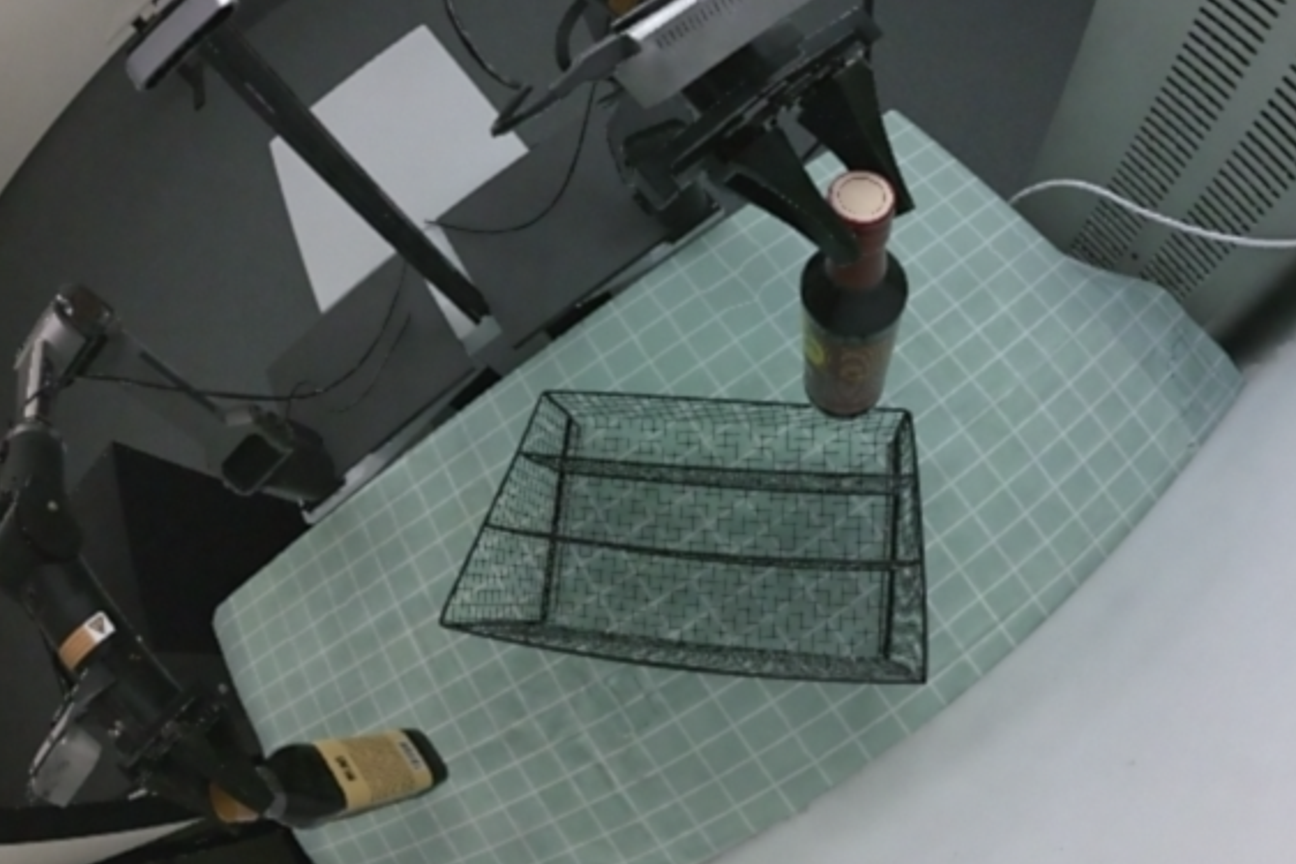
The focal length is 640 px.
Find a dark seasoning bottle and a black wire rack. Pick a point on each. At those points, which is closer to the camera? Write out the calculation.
Dark seasoning bottle: pixel (833, 339), depth ~ 34.9 cm
Black wire rack: pixel (868, 484), depth ~ 54.4 cm
Compare the depths: 34.9 < 54.4
Closer: dark seasoning bottle
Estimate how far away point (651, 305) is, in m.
0.77
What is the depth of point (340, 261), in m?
0.89
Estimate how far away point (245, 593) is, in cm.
73.7
